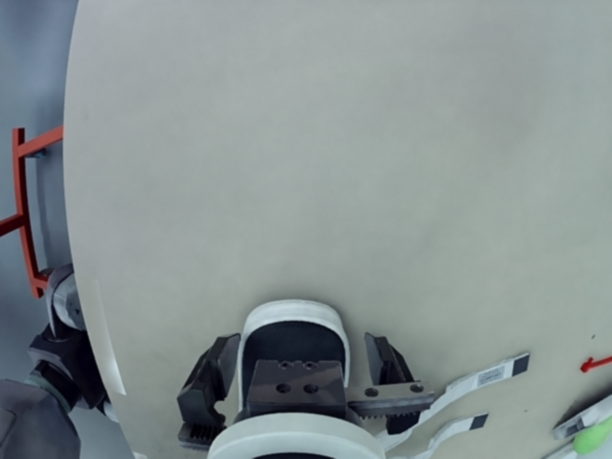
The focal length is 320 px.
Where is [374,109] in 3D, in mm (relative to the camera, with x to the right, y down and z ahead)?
(43, -74, 184)

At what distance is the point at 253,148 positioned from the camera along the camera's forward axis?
0.628 ft

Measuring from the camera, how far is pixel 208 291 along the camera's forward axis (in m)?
0.223

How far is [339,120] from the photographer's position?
0.186 metres

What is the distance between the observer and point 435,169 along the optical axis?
0.640 ft

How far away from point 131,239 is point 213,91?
0.121m

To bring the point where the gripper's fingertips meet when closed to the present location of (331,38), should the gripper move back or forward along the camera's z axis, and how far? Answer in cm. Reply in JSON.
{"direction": "back", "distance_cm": 3.3}

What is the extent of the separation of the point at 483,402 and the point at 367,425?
0.128 metres

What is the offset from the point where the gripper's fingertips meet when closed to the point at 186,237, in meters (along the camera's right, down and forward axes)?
(-0.079, -0.068, 0.007)

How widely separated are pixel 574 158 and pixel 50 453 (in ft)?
2.070

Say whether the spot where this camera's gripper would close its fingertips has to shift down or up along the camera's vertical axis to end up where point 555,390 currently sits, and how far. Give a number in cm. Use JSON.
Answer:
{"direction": "down", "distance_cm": 12.6}

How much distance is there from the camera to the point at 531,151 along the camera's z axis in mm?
189

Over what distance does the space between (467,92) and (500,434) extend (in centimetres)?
39.9

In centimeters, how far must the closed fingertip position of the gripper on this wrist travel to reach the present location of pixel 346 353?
3.6

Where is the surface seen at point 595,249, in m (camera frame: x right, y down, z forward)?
(0.277, 0.019, 0.215)

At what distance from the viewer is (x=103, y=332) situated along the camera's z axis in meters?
0.239

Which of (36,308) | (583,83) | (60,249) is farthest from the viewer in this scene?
(36,308)

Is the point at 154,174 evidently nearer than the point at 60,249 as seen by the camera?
Yes

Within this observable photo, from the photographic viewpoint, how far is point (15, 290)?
1.125m

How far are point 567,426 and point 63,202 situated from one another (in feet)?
5.120

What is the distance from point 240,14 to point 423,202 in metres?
0.170

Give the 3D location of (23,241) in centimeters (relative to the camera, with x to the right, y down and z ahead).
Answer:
(-111.6, 4.9, 90.8)

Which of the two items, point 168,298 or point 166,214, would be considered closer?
point 166,214

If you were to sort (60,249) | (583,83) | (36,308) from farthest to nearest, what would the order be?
(36,308) → (60,249) → (583,83)

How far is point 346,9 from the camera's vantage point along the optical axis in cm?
16.3

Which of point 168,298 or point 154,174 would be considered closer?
point 154,174

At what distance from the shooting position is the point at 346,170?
19.6 centimetres
